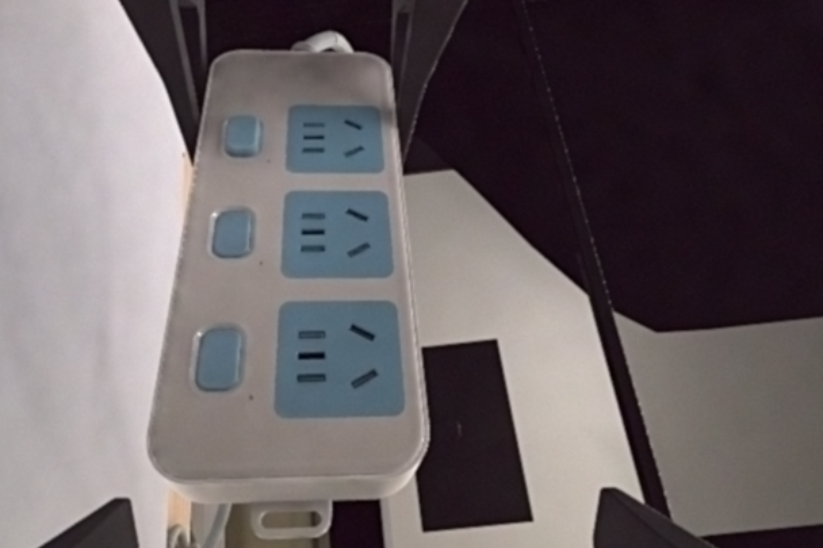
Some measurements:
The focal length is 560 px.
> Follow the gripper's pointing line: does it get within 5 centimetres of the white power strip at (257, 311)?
yes
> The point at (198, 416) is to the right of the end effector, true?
no
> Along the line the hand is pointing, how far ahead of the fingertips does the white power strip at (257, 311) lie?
about 6 centimetres
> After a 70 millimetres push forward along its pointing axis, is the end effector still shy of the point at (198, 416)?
no
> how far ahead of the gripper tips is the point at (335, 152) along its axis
about 11 centimetres
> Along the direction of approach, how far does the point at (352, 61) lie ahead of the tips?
about 15 centimetres
